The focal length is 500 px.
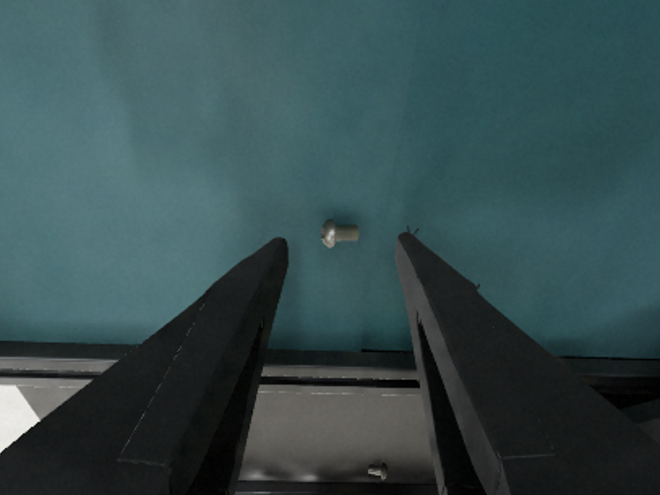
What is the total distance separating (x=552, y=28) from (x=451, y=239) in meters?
0.070

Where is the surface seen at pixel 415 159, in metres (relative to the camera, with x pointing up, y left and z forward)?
(0.024, -0.023, 0.131)

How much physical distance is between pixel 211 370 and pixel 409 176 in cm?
7.4

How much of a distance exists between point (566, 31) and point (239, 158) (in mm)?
85

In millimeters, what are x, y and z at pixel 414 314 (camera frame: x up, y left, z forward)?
(-15, -21, 128)

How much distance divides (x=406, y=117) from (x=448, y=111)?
0.011 metres

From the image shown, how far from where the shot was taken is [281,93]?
11.5 cm

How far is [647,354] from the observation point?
0.200 m

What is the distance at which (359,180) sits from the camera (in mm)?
137

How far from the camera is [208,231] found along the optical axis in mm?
152

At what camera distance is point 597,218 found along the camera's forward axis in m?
0.148

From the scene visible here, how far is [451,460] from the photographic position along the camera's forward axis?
110 mm

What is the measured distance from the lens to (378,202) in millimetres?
143

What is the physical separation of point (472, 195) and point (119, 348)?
0.435 ft

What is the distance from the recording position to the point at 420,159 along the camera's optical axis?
131 millimetres

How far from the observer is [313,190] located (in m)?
0.139

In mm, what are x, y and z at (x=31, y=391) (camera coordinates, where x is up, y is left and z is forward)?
(-63, 136, 240)
